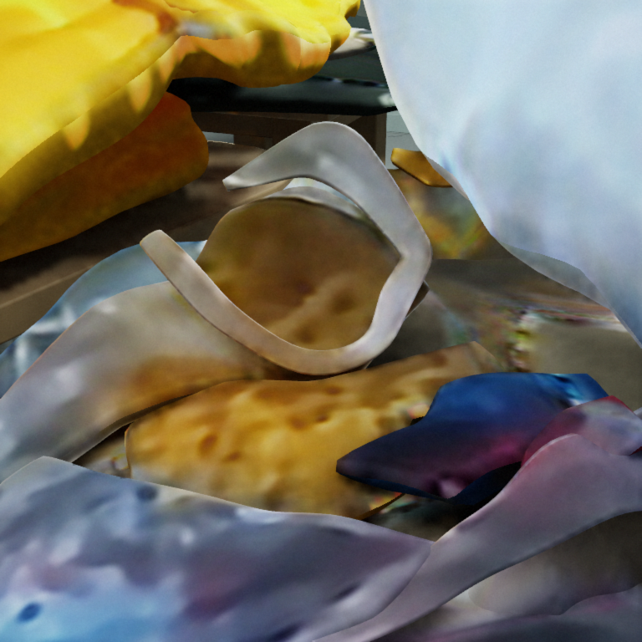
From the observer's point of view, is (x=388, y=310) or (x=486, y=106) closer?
(x=486, y=106)

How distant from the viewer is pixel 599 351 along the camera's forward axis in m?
0.486

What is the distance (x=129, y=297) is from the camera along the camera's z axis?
0.387 meters

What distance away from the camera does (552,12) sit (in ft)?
0.777

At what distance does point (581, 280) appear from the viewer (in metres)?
0.262

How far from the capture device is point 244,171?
1.392 feet

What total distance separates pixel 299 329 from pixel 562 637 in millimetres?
160

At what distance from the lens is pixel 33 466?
339mm

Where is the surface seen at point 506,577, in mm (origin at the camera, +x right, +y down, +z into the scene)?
(47, 64, 280)

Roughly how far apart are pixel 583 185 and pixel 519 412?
10.5 cm

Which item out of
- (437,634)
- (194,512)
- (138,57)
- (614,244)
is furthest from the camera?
(138,57)

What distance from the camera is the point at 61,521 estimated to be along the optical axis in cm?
31.8

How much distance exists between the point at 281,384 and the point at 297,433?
0.034m

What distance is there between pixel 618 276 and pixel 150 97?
24.9 centimetres

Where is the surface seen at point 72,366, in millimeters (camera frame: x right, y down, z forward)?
(-81, 15, 364)

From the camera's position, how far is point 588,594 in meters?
0.293

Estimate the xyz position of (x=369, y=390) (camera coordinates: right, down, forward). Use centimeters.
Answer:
(1.6, 2.3, 36.4)

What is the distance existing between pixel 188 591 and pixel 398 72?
0.142m

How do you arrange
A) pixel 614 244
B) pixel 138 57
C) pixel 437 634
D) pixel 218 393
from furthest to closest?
pixel 138 57
pixel 218 393
pixel 437 634
pixel 614 244

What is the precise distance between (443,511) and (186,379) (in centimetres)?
9.6

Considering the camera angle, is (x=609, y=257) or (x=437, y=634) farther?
(x=437, y=634)

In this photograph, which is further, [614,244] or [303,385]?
[303,385]

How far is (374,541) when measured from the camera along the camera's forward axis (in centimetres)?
27.1
